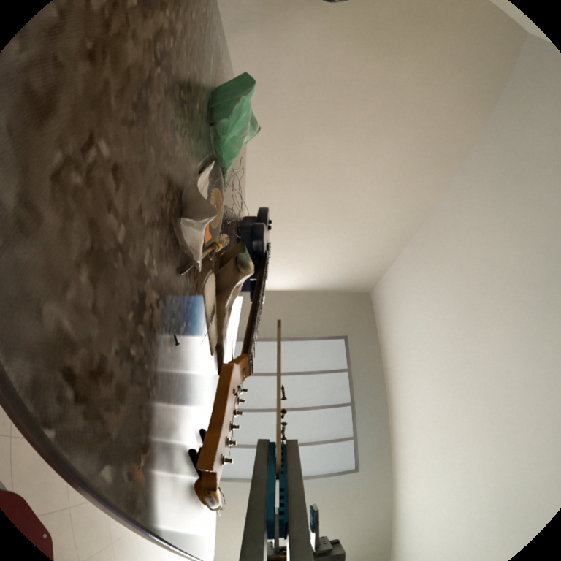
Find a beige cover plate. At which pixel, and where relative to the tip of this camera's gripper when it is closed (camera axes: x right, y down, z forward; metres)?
(279, 360), offset (0.001, -0.048, 0.020)

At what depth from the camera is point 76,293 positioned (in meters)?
0.077

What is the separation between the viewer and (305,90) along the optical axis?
129.7 cm

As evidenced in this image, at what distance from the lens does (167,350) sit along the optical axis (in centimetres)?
18.1

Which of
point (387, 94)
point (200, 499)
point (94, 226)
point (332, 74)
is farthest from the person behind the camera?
point (387, 94)

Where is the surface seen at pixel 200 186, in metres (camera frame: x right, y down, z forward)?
(-0.078, -0.091, 0.222)

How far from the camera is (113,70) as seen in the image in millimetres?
70

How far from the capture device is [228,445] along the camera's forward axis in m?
0.208

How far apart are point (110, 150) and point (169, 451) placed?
20.9cm

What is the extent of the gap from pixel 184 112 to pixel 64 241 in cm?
18.5

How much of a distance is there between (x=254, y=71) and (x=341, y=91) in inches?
22.99

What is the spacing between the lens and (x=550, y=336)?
0.899 m

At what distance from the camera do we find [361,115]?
144.4 cm

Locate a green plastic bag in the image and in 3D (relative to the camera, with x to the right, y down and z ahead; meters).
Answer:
(235,96), at (-0.060, -0.247, 0.266)

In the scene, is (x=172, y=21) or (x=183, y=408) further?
(x=183, y=408)

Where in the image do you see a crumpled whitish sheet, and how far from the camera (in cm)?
(196, 207), 21.1 cm

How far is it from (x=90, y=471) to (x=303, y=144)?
6.529 feet

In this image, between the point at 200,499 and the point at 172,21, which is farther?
the point at 200,499

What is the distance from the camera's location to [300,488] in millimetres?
75

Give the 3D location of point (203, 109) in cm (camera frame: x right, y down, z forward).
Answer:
(-9.5, -21.1, 24.8)

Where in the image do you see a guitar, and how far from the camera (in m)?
(217,433), 0.192 m
